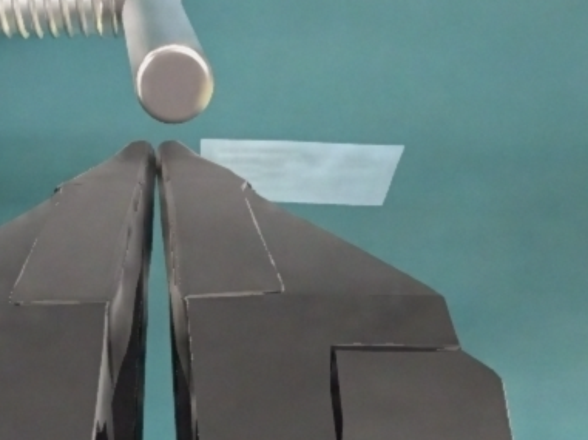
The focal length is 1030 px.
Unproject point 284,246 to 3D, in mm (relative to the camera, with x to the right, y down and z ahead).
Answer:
(-1, 3, 111)

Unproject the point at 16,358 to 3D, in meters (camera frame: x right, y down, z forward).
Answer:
(-0.025, 0.012, 0.089)

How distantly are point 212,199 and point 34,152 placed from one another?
0.461ft

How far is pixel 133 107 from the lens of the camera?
254mm

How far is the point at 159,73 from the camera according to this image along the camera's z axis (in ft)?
0.462

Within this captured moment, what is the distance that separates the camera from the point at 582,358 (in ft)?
1.029

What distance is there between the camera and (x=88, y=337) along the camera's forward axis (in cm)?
9.2

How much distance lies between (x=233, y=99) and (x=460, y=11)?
5.7cm

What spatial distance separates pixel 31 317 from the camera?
0.307 ft

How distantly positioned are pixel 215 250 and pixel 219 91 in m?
0.151

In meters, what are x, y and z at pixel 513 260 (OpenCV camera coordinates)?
(0.060, 0.011, 0.292)

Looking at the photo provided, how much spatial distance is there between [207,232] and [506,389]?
221 mm

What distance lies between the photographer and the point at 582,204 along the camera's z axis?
11.19 inches

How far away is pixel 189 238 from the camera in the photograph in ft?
0.372

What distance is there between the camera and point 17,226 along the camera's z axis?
12.1 cm

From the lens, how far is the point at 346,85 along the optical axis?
0.847 ft
